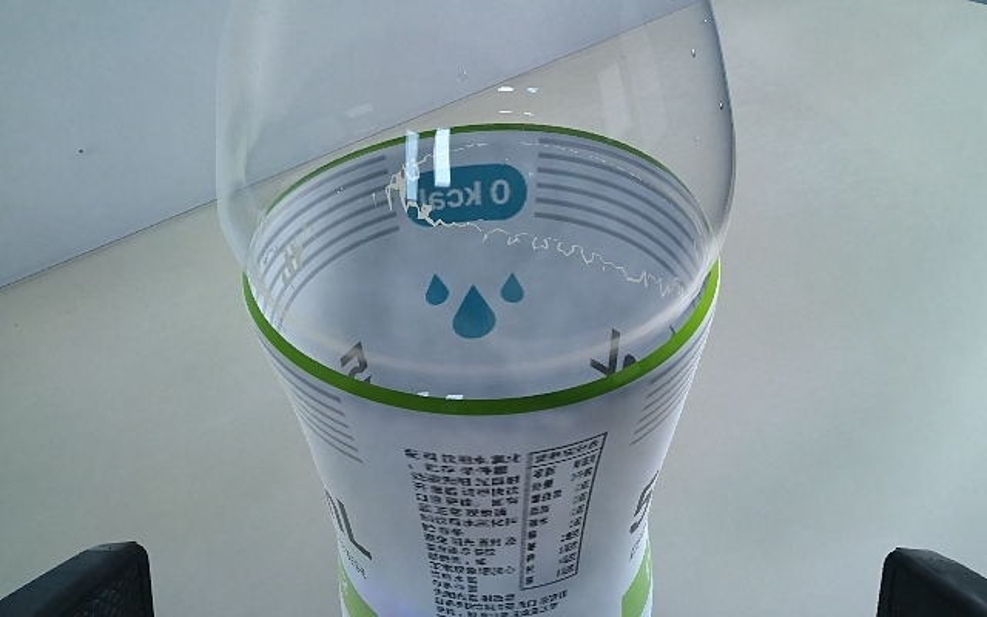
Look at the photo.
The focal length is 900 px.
Operator: Which of these is nearer to the robot's fingertips: pixel 838,139 or pixel 138,525? Tell me briefly.
Robot: Weighing pixel 838,139 against pixel 138,525, the one closer to the hand is pixel 138,525.
Operator: Robot, is pixel 583,605 under 0.8 inches from your finger tips?
Robot: No.
